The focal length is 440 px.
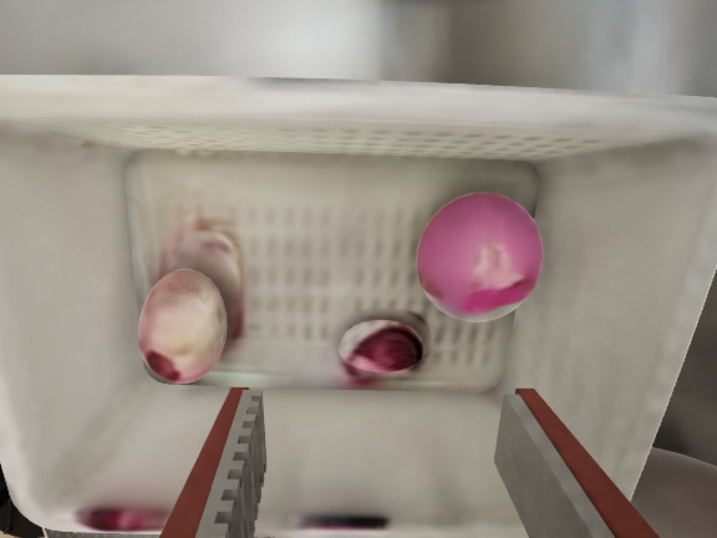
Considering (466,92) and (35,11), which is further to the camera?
(35,11)

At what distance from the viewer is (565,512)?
0.230 feet

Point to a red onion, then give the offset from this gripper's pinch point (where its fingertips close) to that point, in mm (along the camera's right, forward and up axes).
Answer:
(461,267), offset (31, 62, 35)

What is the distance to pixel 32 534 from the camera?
0.896m

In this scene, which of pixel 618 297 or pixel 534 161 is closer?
pixel 618 297

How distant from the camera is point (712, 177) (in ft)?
0.419

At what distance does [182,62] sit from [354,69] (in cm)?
6.8

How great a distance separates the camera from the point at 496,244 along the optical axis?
15.6cm

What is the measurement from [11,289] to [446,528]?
168 millimetres

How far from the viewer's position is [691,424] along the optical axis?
243 mm

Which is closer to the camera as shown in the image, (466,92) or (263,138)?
(466,92)

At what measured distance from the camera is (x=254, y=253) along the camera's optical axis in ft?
0.639

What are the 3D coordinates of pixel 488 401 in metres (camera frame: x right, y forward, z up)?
(0.063, 0.220, -0.065)

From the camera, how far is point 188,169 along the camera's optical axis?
0.596ft

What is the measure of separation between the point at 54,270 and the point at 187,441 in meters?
0.087

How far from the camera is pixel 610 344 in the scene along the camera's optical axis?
161 mm

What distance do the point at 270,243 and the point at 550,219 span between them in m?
0.119

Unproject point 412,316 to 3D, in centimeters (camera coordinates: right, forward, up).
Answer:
(2.5, 21.0, -2.2)
